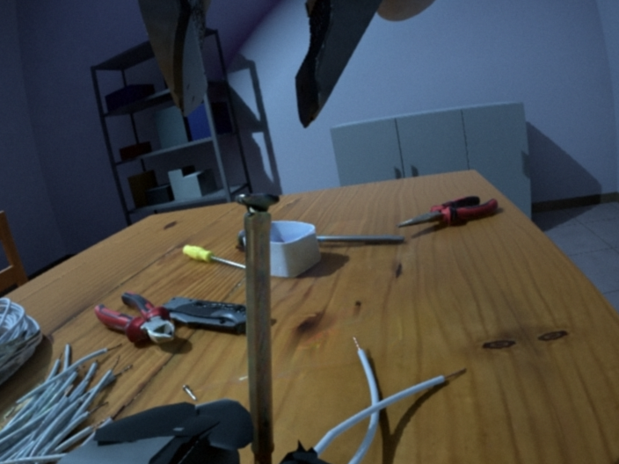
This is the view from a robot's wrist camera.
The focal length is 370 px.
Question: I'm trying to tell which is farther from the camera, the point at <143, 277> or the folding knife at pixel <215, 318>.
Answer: the point at <143, 277>

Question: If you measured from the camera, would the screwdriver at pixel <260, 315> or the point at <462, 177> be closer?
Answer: the screwdriver at pixel <260, 315>

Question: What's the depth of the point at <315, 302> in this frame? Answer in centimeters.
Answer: 34.9 centimeters

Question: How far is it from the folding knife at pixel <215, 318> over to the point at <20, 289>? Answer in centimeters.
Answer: 51.1 centimeters

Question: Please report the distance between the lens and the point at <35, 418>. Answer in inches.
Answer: 7.9 inches

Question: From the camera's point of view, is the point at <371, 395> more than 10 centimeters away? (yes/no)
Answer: yes

